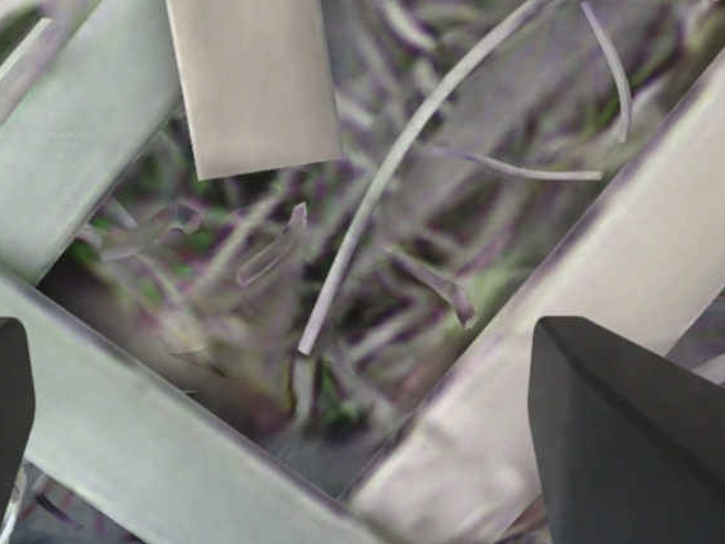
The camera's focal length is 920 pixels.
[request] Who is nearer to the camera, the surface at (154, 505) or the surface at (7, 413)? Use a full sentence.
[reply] In the depth comparison of the surface at (154, 505) and the surface at (7, 413), the closer one is the surface at (7, 413).
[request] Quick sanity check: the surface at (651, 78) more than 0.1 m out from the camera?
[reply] Yes
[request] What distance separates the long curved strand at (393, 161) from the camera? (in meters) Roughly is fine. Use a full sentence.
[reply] The image puts the long curved strand at (393, 161) at a depth of 0.17 m.
